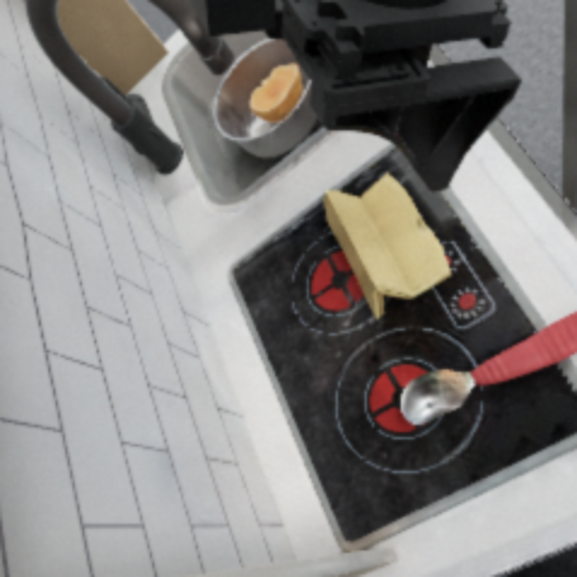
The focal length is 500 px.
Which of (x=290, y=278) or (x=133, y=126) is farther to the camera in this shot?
(x=133, y=126)

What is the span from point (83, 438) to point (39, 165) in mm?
227

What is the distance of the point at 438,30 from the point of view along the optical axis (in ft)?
0.810

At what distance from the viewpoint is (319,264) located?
43.3 cm

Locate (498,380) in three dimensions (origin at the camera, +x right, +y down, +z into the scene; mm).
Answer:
(137, 62, 312)

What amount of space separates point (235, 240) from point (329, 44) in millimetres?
272

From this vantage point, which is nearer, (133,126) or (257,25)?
(257,25)

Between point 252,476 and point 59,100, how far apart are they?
1.225 feet

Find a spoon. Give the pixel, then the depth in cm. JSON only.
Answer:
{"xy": [428, 401], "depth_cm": 33.0}

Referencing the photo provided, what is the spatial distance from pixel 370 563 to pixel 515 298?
7.91 inches

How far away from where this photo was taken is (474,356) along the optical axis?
1.104ft

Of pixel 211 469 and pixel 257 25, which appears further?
pixel 211 469

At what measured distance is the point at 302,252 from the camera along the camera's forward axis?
447mm

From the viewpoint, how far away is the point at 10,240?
30.7 centimetres

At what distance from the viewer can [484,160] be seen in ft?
1.322

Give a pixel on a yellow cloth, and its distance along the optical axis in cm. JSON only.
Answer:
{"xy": [409, 259], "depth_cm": 38.5}

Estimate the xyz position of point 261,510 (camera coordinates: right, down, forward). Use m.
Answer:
(-0.020, 0.166, 0.340)

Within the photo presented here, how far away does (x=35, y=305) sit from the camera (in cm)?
28.5

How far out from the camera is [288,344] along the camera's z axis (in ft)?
1.362
